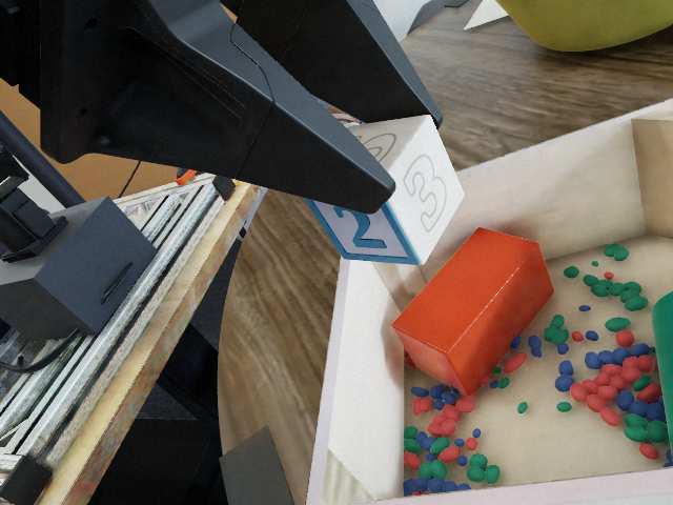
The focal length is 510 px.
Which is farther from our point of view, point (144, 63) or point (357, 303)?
point (357, 303)

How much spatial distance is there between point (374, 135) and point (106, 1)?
75mm

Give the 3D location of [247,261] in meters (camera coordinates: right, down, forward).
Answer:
(-0.062, 0.006, 0.357)

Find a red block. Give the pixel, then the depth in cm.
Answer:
[464, 312], 18.7 cm

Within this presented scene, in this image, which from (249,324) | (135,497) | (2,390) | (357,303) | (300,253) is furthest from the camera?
(135,497)

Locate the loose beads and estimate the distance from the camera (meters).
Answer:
(638, 409), 0.161 meters

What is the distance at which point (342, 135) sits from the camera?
0.12 meters

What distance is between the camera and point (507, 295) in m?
0.19

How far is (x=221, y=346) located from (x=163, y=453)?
4.375 ft

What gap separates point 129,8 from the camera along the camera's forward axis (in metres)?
0.10

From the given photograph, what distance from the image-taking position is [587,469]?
0.16 metres

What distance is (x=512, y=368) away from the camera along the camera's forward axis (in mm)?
192

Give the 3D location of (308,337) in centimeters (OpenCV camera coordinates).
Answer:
(-1.5, 4.5, 27.0)

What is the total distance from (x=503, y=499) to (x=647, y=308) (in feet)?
0.38

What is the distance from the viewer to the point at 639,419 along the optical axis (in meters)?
0.16

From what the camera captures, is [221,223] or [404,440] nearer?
[404,440]

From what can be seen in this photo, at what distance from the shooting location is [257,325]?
0.979 feet

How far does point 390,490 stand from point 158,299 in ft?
1.80

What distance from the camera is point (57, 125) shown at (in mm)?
108
